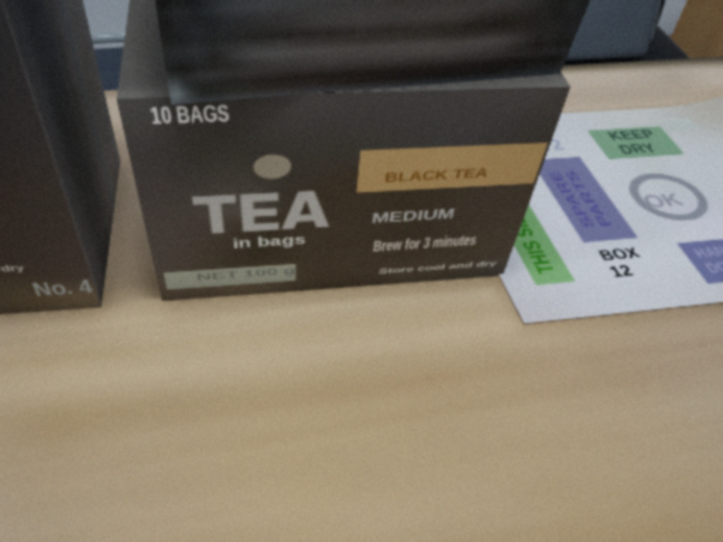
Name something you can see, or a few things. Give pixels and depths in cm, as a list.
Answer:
- dark tea box (389,174): 23.8 cm

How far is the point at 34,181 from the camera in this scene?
21.5cm

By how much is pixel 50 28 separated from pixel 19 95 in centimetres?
3.6

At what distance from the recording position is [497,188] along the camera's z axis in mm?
252

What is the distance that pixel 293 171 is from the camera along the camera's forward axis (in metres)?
0.230

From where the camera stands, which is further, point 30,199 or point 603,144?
point 603,144

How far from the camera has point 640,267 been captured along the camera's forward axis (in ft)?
0.985

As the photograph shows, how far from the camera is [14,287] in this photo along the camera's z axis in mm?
249

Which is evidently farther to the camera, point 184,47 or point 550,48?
point 550,48

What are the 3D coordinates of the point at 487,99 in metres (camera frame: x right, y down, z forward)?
(0.041, -0.056, 0.221)

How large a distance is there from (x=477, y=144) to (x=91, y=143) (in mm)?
149

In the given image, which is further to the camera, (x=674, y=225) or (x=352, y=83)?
(x=674, y=225)

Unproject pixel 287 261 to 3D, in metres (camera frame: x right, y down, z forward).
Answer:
(-0.029, -0.004, 0.263)

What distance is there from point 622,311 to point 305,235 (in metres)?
0.136

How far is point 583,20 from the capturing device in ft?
3.260

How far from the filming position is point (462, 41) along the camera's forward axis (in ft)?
0.683

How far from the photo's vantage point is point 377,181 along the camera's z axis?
24.0 cm

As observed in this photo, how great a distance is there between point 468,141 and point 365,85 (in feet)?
0.144
